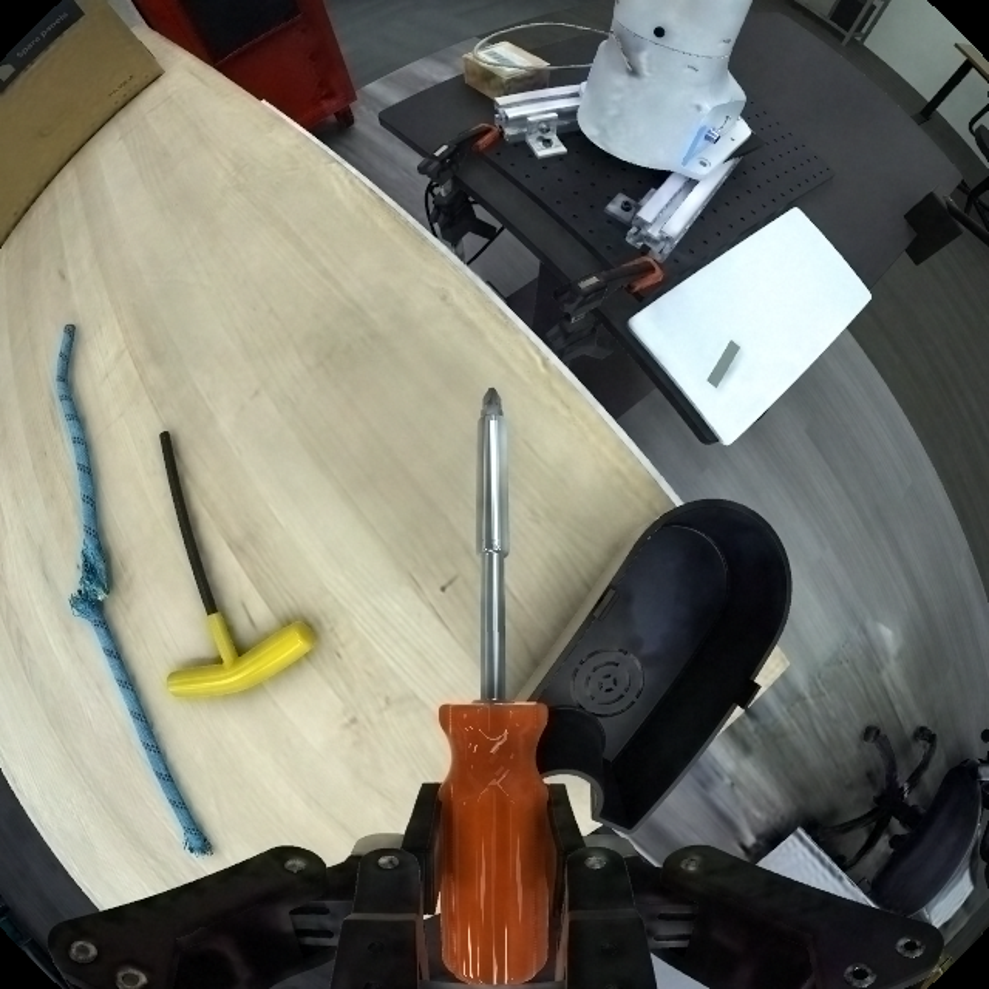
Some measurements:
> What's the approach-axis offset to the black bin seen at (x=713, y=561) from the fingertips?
5.1 in.
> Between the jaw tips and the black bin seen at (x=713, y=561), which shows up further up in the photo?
The black bin seen at (x=713, y=561).
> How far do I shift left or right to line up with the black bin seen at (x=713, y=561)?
Right 5.2 in.
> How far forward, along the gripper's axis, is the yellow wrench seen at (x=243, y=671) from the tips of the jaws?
5.1 in.
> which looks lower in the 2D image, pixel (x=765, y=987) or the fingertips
Pixel (x=765, y=987).
